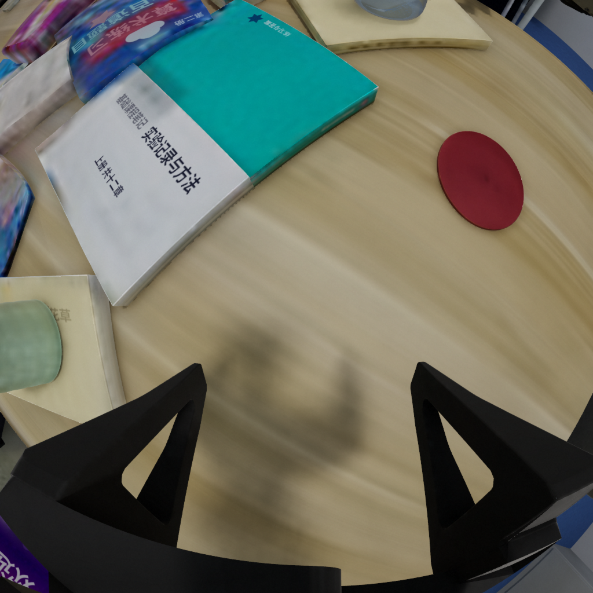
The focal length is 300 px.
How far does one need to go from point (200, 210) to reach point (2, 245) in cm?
27.7

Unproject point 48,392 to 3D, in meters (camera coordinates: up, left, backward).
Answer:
(-0.092, 0.237, -0.201)

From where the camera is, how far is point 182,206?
195 millimetres

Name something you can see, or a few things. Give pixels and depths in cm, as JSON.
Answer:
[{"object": "white teal book", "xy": [117, 199], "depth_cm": 19.8}, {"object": "red round coaster", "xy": [489, 200], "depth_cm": 19.8}, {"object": "whitish rectangular slab", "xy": [51, 85], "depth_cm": 20.0}]

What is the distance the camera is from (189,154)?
194 mm

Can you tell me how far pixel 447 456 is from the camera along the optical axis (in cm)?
8.3

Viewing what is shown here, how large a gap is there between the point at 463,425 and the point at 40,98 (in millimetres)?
468

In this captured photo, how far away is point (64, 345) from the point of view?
19.8 cm

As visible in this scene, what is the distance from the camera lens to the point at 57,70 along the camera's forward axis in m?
0.20

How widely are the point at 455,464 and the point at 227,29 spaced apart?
1.151 ft

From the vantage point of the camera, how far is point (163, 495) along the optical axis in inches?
3.09

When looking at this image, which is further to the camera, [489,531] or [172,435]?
[172,435]

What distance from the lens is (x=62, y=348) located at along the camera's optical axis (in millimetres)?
199

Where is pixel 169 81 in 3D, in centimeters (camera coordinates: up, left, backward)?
(19.3, 11.4, -19.8)

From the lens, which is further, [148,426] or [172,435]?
[172,435]

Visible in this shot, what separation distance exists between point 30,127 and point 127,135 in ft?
0.69

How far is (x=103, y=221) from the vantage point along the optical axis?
0.653ft

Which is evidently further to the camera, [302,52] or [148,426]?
[302,52]
